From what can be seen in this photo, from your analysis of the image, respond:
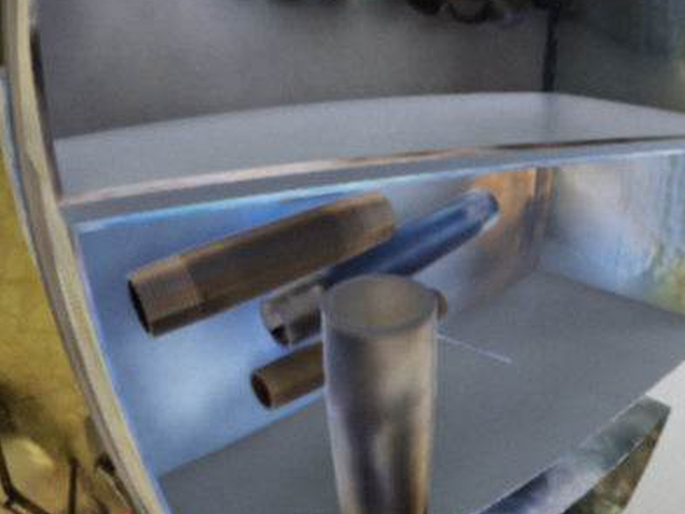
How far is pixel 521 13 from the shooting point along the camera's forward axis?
0.650 ft

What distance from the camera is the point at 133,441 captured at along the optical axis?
7.9 cm

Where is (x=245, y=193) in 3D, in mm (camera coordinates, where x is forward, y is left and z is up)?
(77, 16, 10)

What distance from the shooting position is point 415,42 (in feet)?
0.645

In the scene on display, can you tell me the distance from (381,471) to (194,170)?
63mm

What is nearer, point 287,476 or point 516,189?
point 287,476

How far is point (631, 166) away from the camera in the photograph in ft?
0.878

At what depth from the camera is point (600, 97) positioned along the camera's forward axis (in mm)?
268

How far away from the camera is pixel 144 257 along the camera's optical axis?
0.146 m

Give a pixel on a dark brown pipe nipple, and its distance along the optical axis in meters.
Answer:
(297, 247), 0.157 meters

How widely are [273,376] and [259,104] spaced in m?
0.100

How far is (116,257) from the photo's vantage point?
0.456 feet

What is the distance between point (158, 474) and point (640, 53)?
13.61 inches

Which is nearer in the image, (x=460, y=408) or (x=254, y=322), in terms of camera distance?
(x=254, y=322)

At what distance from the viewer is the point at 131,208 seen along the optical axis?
2.75 inches

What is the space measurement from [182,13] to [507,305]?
253 mm

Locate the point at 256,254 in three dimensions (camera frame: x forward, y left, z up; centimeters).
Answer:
(14.8, 2.7, 0.1)

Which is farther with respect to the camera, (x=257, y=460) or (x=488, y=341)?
(x=488, y=341)
